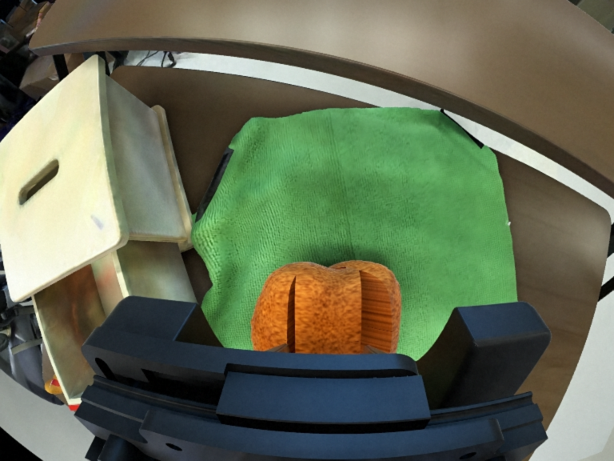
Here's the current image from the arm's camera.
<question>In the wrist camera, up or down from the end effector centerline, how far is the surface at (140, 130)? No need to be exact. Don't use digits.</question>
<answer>eleven centimetres up</answer>
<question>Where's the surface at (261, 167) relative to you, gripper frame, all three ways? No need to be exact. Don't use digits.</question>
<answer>six centimetres to the left, six centimetres up and thirteen centimetres forward</answer>
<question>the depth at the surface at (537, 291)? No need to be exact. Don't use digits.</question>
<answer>twenty-two centimetres</answer>
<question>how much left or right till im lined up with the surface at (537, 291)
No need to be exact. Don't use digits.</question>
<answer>twenty-one centimetres to the right</answer>
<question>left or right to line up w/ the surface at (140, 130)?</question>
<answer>left</answer>
